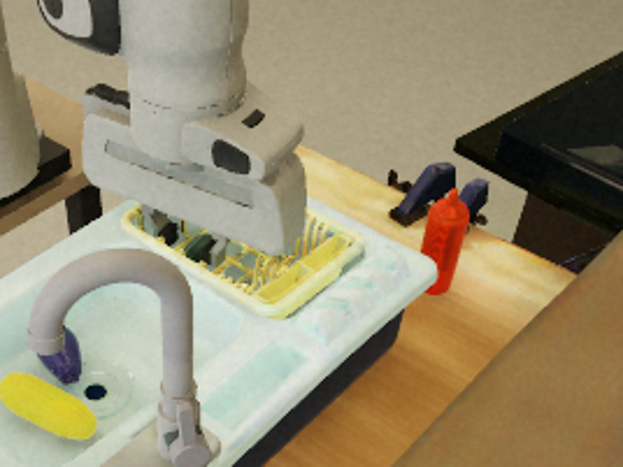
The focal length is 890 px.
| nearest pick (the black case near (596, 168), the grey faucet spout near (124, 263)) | The grey faucet spout |
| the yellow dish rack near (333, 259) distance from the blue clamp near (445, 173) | 24.0 cm |
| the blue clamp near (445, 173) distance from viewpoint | 94.9 cm |
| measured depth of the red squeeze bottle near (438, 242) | 82.2 cm |
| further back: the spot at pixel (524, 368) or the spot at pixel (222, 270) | The spot at pixel (222, 270) |
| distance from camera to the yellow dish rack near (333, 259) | 75.4 cm |
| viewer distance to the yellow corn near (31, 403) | 64.4 cm |
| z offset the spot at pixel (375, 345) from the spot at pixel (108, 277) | 28.6 cm |
